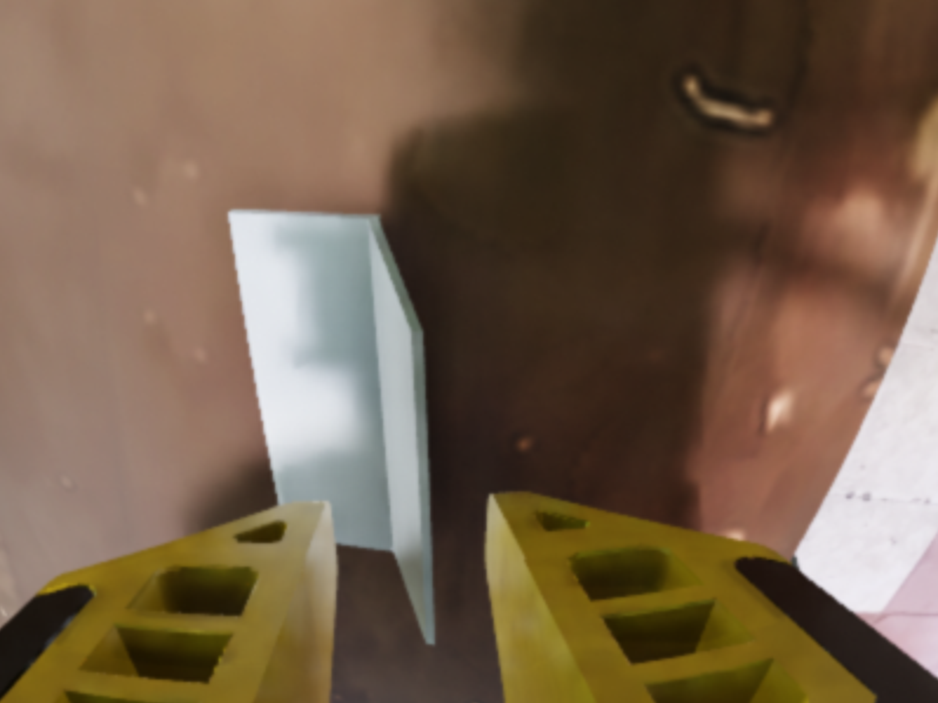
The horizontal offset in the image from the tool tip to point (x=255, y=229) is 2 centimetres left.
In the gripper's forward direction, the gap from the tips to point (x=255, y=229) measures 3 centimetres.
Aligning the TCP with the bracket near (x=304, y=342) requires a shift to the left.
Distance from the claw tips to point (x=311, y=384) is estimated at 3 centimetres.
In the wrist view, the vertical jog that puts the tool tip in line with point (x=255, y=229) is 3 centimetres up.
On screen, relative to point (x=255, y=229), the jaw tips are lower.
